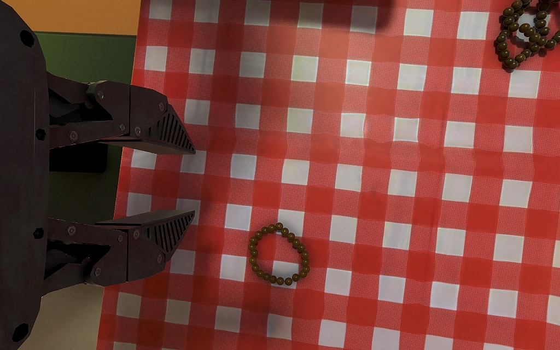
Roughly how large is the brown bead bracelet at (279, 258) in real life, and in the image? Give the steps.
Physical size: about 6.3 cm
Edges: (255, 232), (298, 280)
Size in pixels = sqrt((298 - 255)^2 + (280 - 232)^2) = 64 px
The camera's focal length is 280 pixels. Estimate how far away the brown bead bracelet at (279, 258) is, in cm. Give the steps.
Depth = focal length * physical size / size in pixels = 280 * 6.3 / 64 = 27.6 cm
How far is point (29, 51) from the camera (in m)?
0.07
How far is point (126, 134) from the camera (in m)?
0.13
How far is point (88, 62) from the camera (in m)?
0.73
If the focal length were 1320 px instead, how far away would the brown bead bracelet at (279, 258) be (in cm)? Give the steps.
Depth = focal length * physical size / size in pixels = 1320 * 6.3 / 64 = 129.9 cm
